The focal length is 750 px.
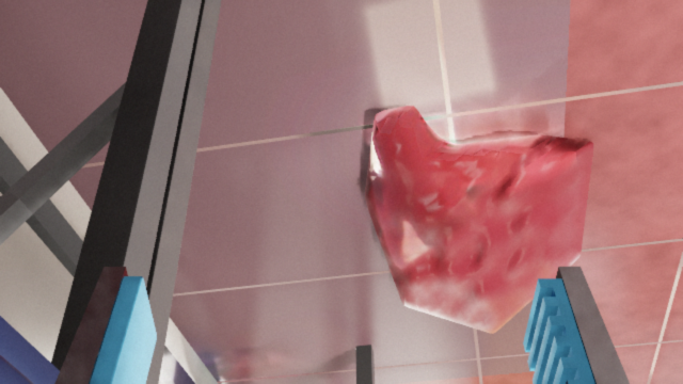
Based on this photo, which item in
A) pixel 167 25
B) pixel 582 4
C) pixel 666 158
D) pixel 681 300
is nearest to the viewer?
pixel 167 25

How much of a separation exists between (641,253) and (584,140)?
37.9 centimetres

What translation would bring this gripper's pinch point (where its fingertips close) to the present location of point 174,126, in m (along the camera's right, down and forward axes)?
(-0.149, -0.078, 0.541)

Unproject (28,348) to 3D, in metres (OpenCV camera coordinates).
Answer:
(-0.174, 0.087, 0.416)

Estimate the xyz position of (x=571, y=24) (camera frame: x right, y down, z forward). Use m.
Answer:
(0.323, -0.236, 1.053)

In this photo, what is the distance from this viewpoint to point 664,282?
1.57m

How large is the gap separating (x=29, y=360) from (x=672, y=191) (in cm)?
120.1

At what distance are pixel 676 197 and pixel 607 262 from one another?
0.716 ft

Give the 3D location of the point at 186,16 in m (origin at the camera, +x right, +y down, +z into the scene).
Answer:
(-0.153, -0.173, 0.739)

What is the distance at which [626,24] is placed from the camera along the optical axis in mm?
1053

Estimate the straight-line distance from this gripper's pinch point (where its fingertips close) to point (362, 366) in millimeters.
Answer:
1664

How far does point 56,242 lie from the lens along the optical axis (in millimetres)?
1178

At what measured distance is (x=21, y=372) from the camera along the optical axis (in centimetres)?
41.1

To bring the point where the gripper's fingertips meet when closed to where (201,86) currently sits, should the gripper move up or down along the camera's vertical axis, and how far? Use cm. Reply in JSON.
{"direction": "up", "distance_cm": 12.6}

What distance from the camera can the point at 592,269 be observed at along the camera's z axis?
1531 mm

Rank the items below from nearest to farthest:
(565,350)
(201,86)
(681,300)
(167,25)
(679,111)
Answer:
(565,350) < (167,25) < (201,86) < (679,111) < (681,300)

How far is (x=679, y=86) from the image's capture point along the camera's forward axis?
1.15 meters

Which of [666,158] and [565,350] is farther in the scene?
[666,158]

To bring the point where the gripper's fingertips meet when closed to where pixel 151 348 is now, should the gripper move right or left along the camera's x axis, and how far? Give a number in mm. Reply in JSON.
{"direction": "left", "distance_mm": 33}

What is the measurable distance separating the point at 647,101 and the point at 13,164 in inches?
37.80

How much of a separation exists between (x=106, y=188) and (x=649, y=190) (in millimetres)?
1047

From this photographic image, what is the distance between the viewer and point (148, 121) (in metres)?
0.63

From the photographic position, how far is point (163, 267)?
606mm

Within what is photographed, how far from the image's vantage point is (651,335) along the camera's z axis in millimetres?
1744

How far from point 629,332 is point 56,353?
1516 millimetres

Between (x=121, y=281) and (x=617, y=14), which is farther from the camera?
(x=617, y=14)
